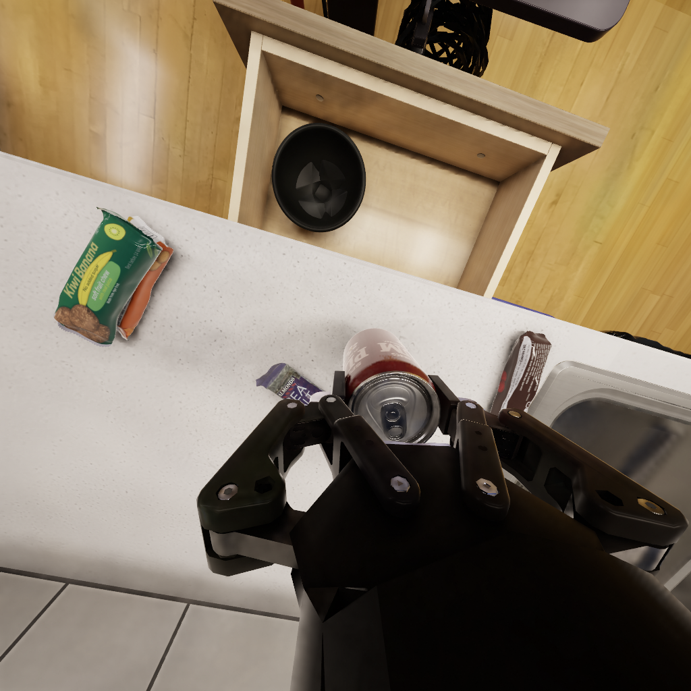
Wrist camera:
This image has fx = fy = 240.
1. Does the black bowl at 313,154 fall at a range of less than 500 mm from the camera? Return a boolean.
True
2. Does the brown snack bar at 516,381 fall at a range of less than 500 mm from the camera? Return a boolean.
True
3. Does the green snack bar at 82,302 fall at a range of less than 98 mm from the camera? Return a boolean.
False
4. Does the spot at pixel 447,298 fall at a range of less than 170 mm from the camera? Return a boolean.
False
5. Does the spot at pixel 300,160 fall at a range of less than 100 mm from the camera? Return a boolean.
False
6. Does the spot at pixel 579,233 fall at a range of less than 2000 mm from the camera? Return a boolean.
True
